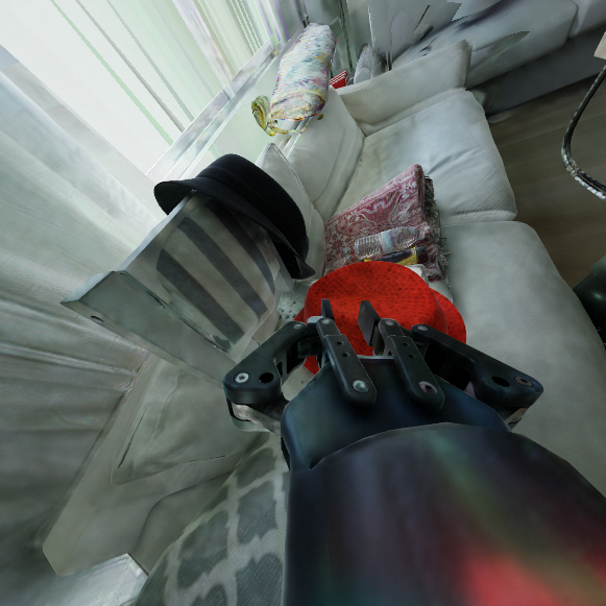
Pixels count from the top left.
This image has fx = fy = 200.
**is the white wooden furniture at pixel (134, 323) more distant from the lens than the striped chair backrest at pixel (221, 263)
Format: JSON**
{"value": false}

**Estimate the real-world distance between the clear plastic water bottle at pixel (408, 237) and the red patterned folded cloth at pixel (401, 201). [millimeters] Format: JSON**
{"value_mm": 127}

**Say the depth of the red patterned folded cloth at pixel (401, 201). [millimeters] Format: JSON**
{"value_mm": 598}

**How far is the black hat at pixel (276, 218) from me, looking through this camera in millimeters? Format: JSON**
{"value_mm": 300}

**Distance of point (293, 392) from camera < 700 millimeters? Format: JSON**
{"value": true}

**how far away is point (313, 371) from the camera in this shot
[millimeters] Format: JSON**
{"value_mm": 291}

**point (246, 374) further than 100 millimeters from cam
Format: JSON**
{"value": false}

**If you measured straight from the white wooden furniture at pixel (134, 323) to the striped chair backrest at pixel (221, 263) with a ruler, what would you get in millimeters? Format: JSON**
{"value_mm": 106}

